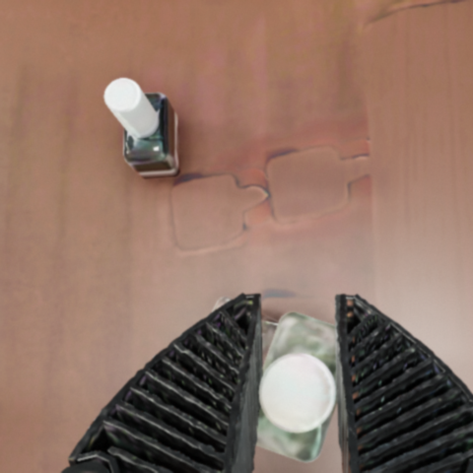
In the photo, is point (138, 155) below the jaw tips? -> no
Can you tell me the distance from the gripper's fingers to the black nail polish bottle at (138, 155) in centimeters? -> 18.2 centimeters
